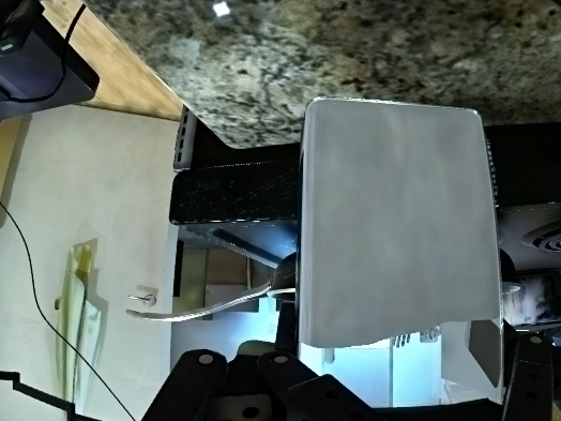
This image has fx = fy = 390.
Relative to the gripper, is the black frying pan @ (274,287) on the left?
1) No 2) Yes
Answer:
2) Yes
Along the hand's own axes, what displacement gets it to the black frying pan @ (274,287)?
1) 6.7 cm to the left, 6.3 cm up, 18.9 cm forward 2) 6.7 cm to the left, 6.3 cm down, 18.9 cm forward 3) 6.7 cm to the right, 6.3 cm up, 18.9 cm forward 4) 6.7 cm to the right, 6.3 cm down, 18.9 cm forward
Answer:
2) 6.7 cm to the left, 6.3 cm down, 18.9 cm forward
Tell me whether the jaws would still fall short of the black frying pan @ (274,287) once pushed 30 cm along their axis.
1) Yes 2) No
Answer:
2) No
